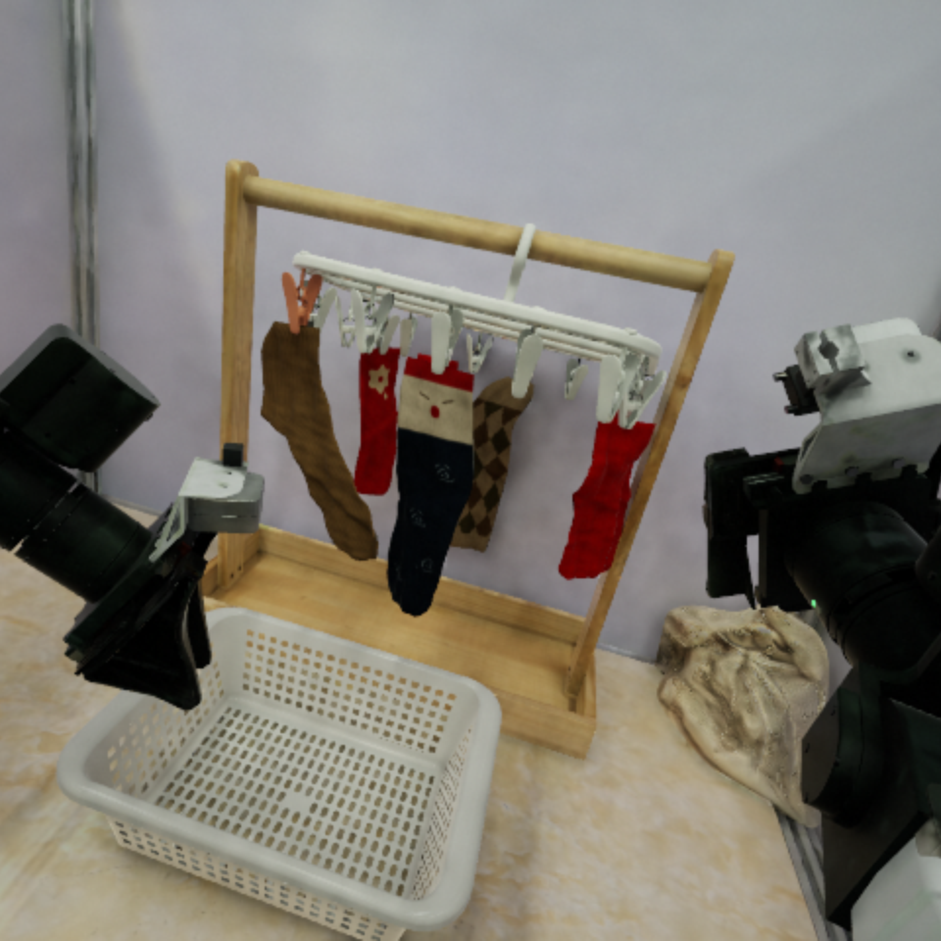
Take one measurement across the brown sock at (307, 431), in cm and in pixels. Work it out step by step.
True span ≈ 22.3 cm
Opposite edges: (276, 321), (340, 548)
Span in pixels = √((340 − 276)² + (548 − 321)²) = 236 px
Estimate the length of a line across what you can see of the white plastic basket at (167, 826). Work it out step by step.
True span ≈ 34.8 cm
Opposite edges: (100, 710), (481, 829)
Span in pixels = √((481 − 100)² + (829 − 710)²) = 399 px
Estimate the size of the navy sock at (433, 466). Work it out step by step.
True span ≈ 21.8 cm
Opposite edges: (423, 613), (440, 374)
Span in pixels = √((440 − 423)² + (613 − 374)²) = 240 px
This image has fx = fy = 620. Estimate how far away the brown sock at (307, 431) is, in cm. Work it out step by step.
Distance = focal length × true span ÷ span in pixels = 620 × 22.3 ÷ 236 = 58.6 cm
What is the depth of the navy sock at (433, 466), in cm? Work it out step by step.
Distance = focal length × true span ÷ span in pixels = 620 × 21.8 ÷ 240 = 56.3 cm
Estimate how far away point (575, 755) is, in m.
0.740
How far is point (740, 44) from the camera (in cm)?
71.0
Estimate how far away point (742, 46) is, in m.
0.711
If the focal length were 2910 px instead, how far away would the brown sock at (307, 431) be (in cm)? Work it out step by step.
Distance = focal length × true span ÷ span in pixels = 2910 × 22.3 ÷ 236 = 275.0 cm
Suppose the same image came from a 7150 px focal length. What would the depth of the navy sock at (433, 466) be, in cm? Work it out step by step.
Distance = focal length × true span ÷ span in pixels = 7150 × 21.8 ÷ 240 = 649.5 cm
